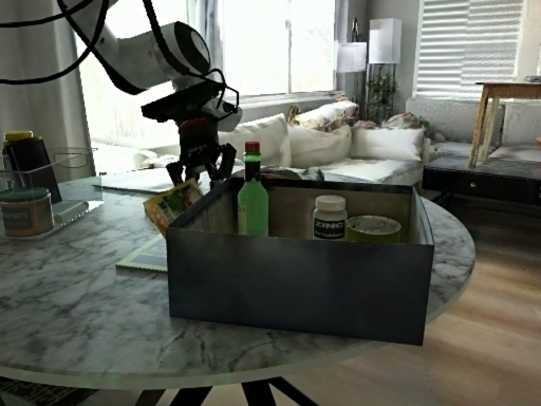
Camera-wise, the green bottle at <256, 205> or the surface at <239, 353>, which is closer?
surface at <239, 353>
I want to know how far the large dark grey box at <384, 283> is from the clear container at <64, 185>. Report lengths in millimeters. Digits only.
669
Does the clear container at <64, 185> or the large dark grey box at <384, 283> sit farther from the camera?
clear container
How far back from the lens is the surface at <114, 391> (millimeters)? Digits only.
1531
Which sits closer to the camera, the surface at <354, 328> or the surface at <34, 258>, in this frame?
surface at <354, 328>
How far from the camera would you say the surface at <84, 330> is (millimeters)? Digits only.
534
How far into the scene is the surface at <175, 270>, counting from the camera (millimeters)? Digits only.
543
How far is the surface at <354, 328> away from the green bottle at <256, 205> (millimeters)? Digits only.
270
